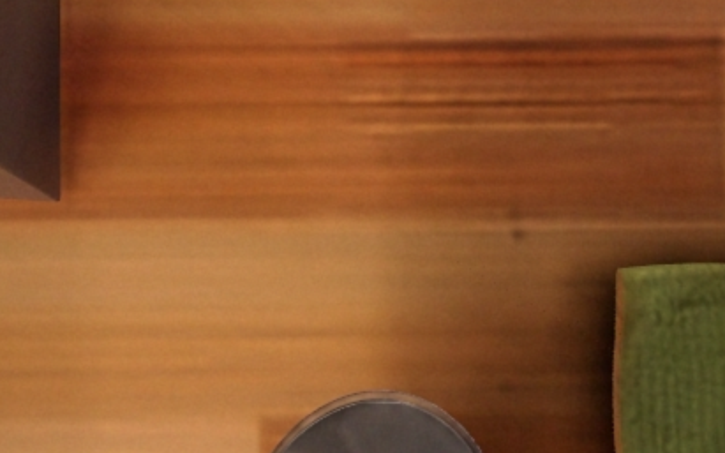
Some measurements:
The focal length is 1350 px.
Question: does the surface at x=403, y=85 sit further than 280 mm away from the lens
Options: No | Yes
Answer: No

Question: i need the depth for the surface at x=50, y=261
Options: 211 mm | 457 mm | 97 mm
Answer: 211 mm

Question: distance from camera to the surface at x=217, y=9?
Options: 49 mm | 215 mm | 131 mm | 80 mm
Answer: 215 mm

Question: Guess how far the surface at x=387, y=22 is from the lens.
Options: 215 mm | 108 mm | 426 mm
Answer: 215 mm

